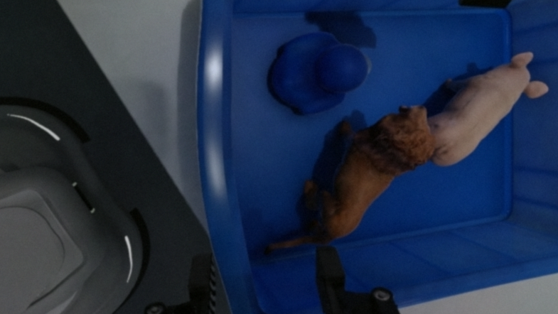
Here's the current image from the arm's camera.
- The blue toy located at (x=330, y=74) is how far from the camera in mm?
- about 230 millimeters
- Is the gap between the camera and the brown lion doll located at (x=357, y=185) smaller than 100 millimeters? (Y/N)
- N
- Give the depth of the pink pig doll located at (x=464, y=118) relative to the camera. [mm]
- about 252 millimeters
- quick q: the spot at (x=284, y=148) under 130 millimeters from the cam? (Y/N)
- N
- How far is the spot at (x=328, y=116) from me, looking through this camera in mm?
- about 274 millimeters
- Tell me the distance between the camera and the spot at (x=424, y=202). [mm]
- about 304 millimeters
